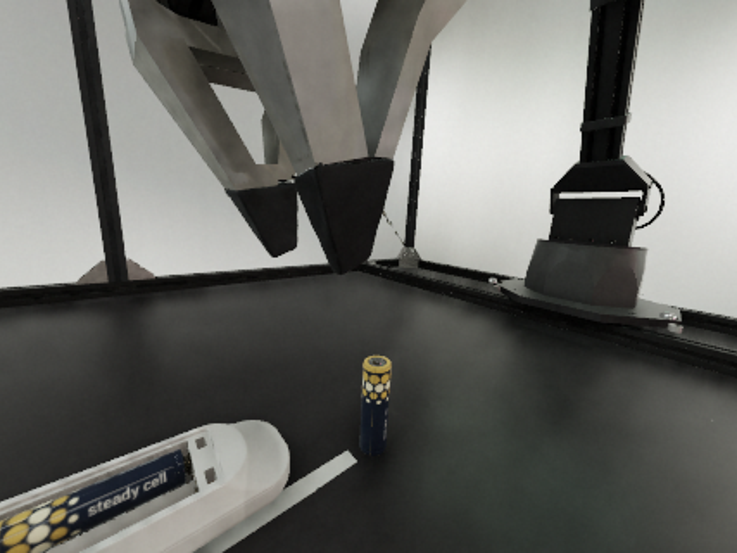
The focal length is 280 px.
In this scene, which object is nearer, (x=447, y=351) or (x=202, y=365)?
(x=202, y=365)

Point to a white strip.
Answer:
[296, 496]

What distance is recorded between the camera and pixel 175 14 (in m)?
0.09

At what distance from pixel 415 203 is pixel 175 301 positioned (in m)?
0.55

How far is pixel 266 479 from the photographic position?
0.12 meters

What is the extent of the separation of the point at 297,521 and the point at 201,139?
0.489 ft

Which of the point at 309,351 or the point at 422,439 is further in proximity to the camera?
the point at 309,351

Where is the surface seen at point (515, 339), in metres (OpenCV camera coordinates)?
(0.161, 0.068, 0.294)

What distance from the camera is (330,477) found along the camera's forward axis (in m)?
0.13

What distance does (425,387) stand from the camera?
0.668ft

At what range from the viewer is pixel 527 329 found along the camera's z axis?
325 mm

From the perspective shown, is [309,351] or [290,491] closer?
[290,491]

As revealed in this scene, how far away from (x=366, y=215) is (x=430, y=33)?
0.04 metres

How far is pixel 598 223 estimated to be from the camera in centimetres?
34.4

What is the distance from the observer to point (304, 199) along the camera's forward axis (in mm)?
70

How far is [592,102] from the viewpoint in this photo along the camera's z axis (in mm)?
312

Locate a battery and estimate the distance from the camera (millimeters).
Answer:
[373,382], 135 millimeters

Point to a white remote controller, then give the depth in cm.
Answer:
[223, 489], 10.7 cm

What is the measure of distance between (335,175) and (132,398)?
0.21 meters

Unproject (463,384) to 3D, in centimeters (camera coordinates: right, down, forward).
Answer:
(7.4, 8.2, 20.9)
